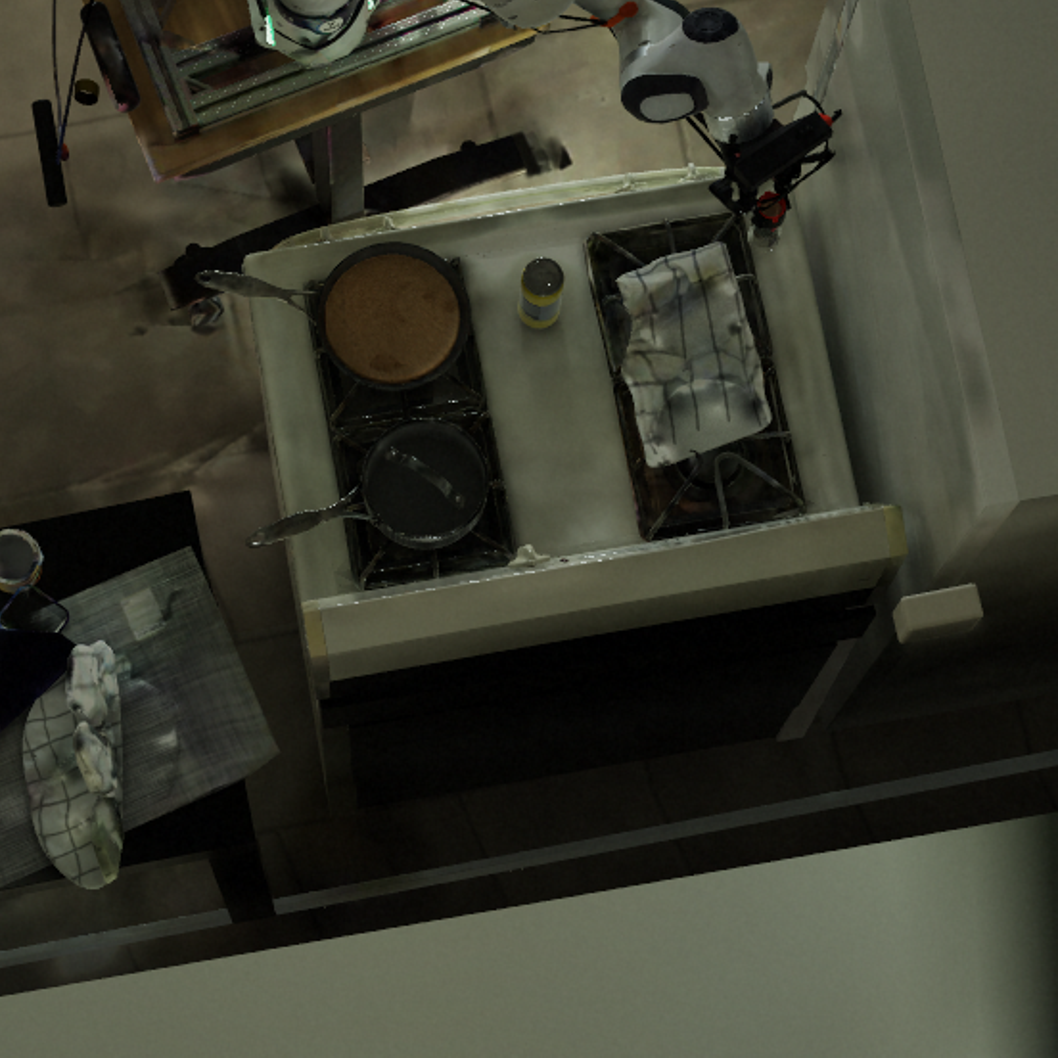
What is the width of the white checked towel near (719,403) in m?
0.19 m
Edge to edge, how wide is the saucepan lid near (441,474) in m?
0.16 m
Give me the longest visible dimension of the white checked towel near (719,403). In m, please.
0.27 m
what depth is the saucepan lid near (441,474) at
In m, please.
4.38 m
